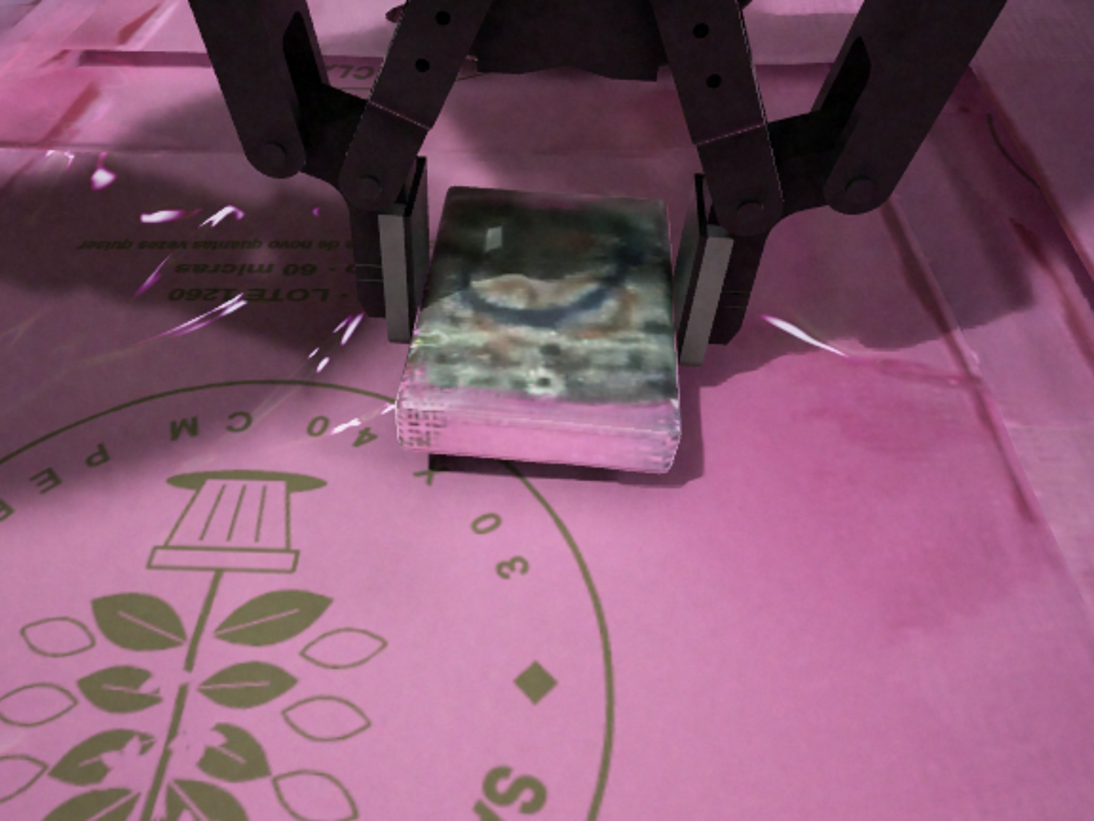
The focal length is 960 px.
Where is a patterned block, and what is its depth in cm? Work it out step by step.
Location: (574, 356)
Opposite edges: (418, 315), (675, 338)
Size in pixels = sqrt((675 - 418)^2 + (338 - 315)^2) = 258 px
True size ≈ 5.5 cm
Depth = focal length * true size / size in pixels = 960 * 5.5 / 258 = 20.5 cm
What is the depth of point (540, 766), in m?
0.16
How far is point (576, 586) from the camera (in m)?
0.18
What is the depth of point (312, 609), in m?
0.18
